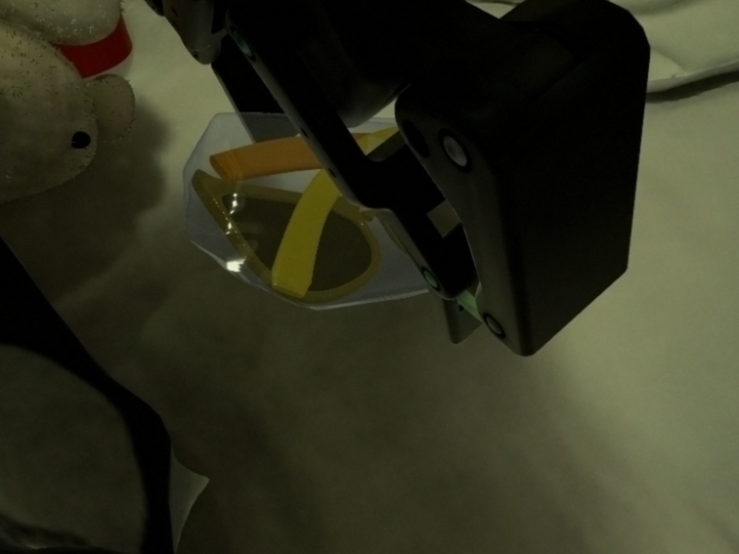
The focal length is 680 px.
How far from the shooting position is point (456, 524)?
21.0 cm

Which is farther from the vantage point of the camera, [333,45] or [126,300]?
[126,300]

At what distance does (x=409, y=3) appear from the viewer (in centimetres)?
9.5

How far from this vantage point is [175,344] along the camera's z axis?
0.237 meters

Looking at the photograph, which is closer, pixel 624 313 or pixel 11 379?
pixel 11 379

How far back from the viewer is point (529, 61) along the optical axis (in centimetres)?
8.1

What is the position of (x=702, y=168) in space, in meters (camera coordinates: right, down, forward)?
(0.148, -0.048, 0.297)

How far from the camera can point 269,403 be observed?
0.743 ft

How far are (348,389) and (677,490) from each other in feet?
0.382

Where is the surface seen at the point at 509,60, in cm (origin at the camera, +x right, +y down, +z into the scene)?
(1.7, -2.7, 8.2)

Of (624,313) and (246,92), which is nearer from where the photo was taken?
(246,92)

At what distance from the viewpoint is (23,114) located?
0.195m

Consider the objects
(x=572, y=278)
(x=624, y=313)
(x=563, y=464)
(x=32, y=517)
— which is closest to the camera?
(x=572, y=278)

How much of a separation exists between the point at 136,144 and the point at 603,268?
0.236 m

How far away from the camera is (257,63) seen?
116 millimetres

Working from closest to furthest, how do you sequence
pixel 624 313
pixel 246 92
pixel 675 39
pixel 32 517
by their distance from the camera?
pixel 32 517
pixel 246 92
pixel 624 313
pixel 675 39

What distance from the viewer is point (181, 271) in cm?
25.3

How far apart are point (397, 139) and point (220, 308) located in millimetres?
135

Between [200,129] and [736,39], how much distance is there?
250 mm

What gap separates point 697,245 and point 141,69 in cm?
26.2

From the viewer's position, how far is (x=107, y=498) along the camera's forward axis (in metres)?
0.154

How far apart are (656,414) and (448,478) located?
86mm

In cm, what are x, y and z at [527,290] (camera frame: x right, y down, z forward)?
(2.4, 0.2, 10.2)
